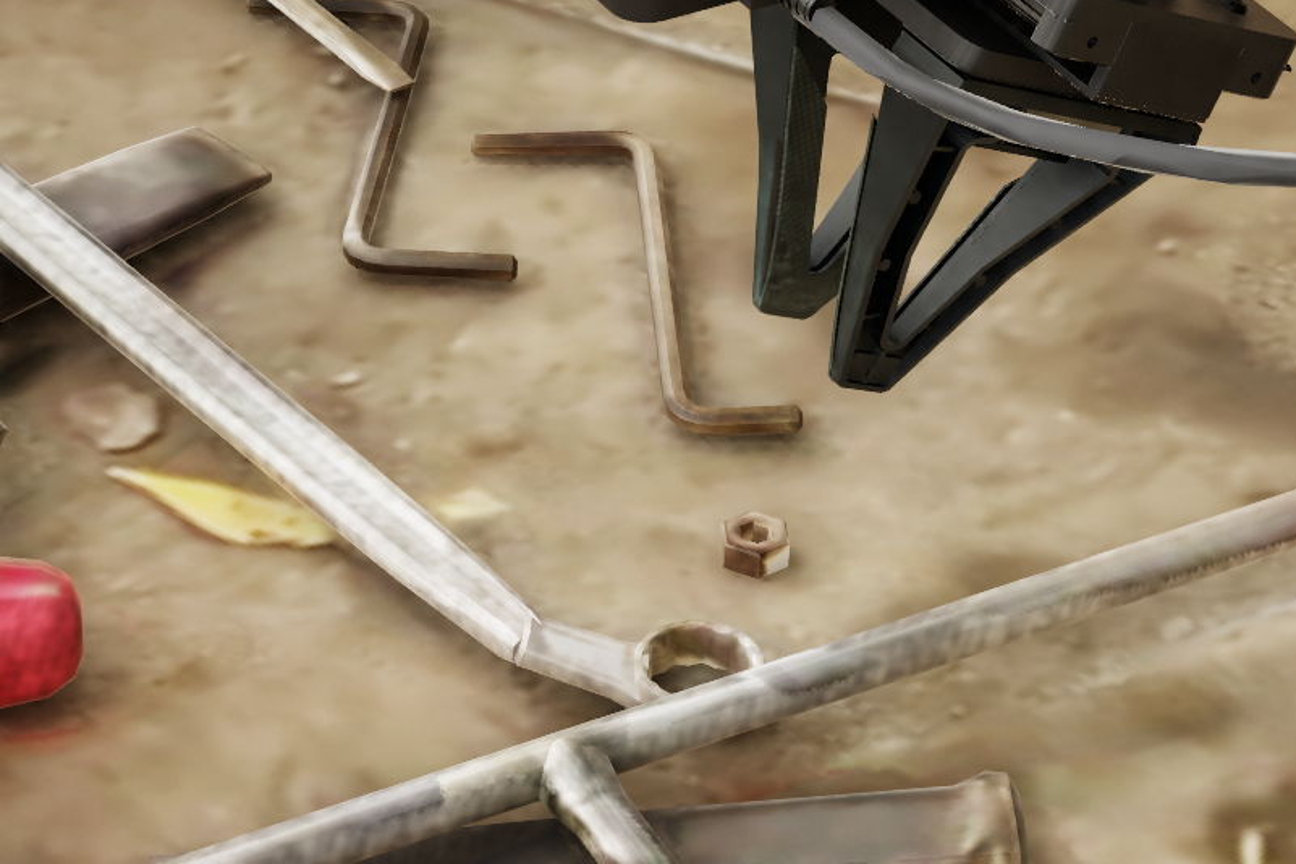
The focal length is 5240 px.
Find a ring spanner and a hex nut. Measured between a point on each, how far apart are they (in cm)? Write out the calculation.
Ring spanner: at (453, 573), depth: about 101.4 cm
Hex nut: at (762, 542), depth: about 104.5 cm
Offset in the image plane: about 6.0 cm
Depth offset = 104.5 - 101.4 = 3.1 cm
Total distance = sqrt(offset in the image plane^2 + depth offset^2) = sqrt(6.0^2 + 3.1^2) = 6.8 cm
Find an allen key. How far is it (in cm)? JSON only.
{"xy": [360, 209], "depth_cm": 113.0}
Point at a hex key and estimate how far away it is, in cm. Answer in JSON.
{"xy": [644, 183], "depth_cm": 114.7}
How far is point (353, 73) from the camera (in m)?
1.19
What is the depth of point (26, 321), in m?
1.10
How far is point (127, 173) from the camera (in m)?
1.12
